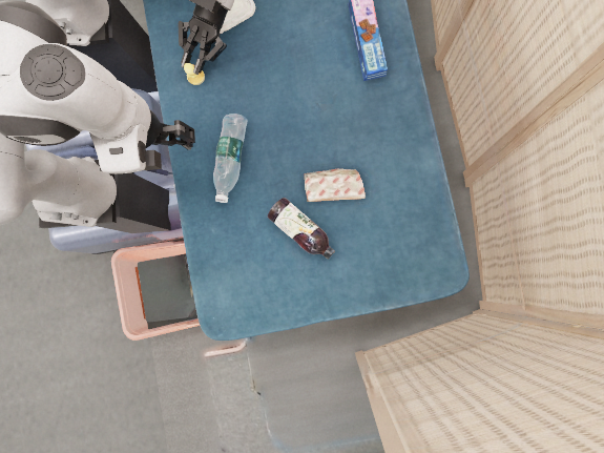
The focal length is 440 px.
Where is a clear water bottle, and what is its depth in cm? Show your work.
Location: (224, 161)
Opposite edges: (222, 195), (235, 113)
Apparent size = √((235 - 222)² + (195 - 113)²) = 83 px
Real size ≈ 20.9 cm
Depth = focal length × real size / apparent size = 440 × 20.9 / 83 = 110.8 cm
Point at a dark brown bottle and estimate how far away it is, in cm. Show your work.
Location: (295, 224)
Opposite edges: (291, 237), (308, 217)
Apparent size = √((308 - 291)² + (237 - 217)²) = 26 px
Real size ≈ 6.5 cm
Depth = focal length × real size / apparent size = 440 × 6.5 / 26 = 110.0 cm
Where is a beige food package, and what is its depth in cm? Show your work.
Location: (334, 185)
Opposite edges: (304, 186), (362, 183)
Apparent size = √((362 - 304)² + (186 - 183)²) = 58 px
Real size ≈ 14.7 cm
Depth = focal length × real size / apparent size = 440 × 14.7 / 58 = 111.5 cm
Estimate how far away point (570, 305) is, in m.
1.105
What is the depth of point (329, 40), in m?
1.165
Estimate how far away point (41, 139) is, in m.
0.596
